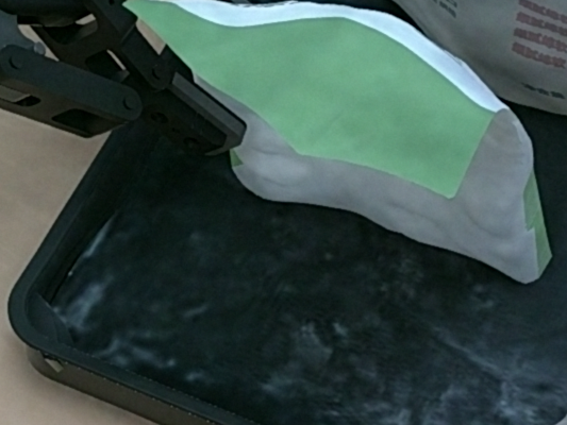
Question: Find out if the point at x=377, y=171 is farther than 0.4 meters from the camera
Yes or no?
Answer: yes

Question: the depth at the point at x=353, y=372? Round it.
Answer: About 0.86 meters from the camera.

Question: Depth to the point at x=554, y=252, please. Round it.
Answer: Looks like 0.89 meters.

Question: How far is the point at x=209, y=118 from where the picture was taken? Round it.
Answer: Close to 0.83 meters.

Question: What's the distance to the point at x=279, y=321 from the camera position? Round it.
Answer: Somewhere near 0.87 meters.

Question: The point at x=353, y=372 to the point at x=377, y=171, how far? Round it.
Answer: Straight line: 0.07 meters.

